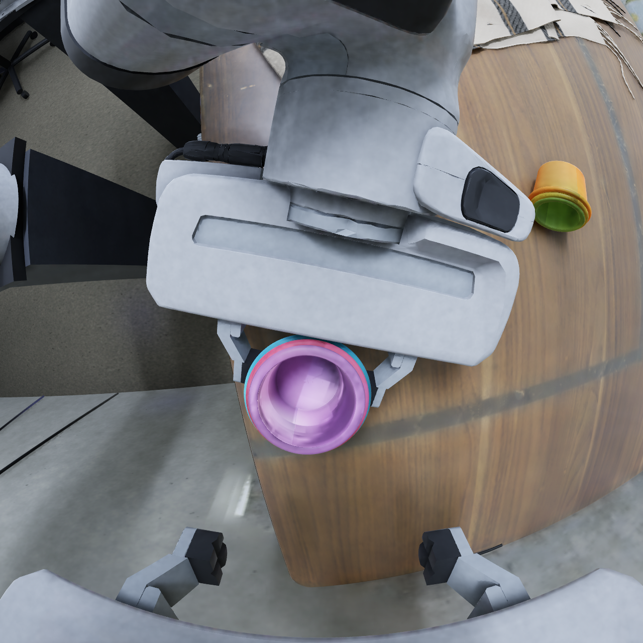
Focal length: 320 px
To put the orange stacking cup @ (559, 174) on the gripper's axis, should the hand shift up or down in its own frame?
Up.

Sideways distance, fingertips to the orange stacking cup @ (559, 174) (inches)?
Right by 7.7 in.

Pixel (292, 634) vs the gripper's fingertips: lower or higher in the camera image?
Lower.

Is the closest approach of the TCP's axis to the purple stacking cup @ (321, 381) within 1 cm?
No.

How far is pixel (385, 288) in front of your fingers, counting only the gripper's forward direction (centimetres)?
6.7 cm.

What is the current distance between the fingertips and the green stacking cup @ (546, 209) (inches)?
12.1 in.

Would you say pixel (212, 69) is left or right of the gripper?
Left.

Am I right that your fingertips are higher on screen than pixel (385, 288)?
No.

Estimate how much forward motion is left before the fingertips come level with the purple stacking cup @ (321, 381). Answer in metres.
0.119 m.

